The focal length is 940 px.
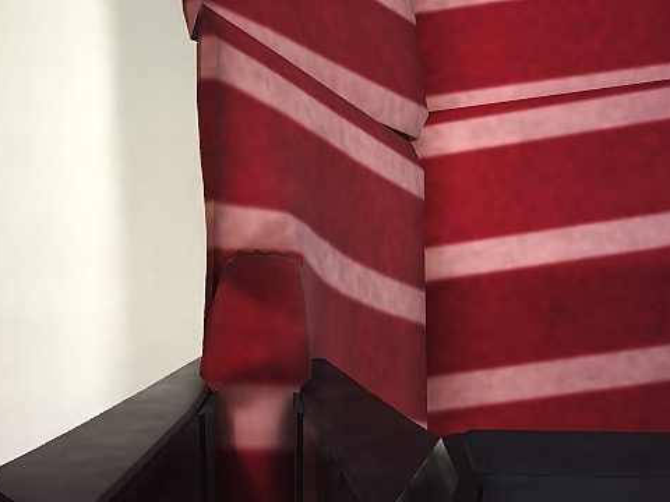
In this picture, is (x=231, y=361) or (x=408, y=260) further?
(x=408, y=260)

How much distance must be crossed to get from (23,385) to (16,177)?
1.89 inches

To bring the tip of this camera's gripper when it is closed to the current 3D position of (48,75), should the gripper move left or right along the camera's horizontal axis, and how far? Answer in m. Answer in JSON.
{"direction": "left", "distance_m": 0.058}

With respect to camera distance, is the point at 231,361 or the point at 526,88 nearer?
the point at 231,361

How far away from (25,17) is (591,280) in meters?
0.144

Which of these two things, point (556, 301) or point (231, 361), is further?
point (556, 301)

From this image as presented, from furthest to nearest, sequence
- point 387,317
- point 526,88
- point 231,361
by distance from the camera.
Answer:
point 526,88 > point 387,317 > point 231,361

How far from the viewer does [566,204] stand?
0.192m

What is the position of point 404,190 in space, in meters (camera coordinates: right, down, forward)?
(0.014, -0.012, 0.186)

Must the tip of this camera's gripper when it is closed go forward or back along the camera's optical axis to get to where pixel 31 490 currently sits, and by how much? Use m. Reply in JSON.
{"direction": "back", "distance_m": 0.050}

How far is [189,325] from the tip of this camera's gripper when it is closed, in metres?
0.085

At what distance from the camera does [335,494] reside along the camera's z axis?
0.252 feet

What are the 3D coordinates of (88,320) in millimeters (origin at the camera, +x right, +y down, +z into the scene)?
(-55, 15, 206)

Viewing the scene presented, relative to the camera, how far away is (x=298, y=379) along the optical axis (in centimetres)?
10.3

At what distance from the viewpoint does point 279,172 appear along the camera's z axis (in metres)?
0.139

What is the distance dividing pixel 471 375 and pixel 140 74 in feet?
0.334

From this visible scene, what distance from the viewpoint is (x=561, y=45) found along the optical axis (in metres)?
0.199

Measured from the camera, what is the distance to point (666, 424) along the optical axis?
18.1 cm

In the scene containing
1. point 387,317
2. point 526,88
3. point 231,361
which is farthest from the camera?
point 526,88

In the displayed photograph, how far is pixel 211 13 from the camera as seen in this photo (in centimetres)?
13.9

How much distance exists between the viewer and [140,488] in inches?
2.95

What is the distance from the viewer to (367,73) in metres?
0.180

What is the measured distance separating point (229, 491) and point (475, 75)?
0.125 metres

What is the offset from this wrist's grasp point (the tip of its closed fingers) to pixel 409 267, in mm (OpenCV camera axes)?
(24, -15, 65)

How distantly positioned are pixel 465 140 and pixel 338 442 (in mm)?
124

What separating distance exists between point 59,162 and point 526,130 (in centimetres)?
10.5

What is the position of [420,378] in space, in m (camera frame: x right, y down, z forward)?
(0.017, 0.025, 0.184)
